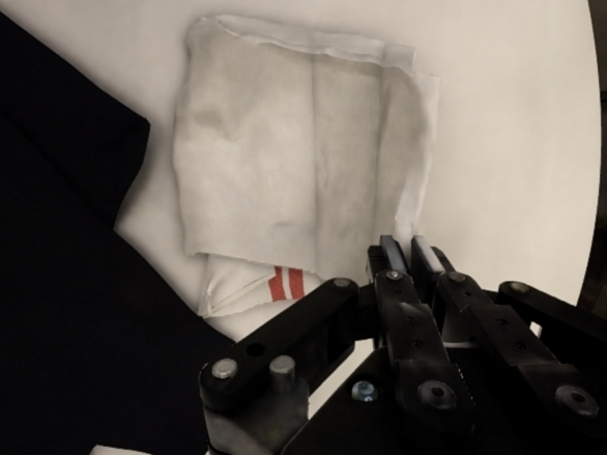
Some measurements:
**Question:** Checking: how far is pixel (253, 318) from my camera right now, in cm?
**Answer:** 27.6 centimetres.

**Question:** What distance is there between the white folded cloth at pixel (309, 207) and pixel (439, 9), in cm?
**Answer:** 13.8 centimetres.

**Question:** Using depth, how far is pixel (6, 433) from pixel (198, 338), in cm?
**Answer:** 18.4 centimetres.

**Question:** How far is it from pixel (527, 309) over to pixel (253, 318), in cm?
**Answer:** 20.7 centimetres.

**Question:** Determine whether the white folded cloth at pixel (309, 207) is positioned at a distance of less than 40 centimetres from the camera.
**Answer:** Yes.

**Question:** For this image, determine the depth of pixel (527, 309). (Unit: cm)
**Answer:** 10.4 centimetres.

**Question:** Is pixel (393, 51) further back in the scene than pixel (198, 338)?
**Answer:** No.

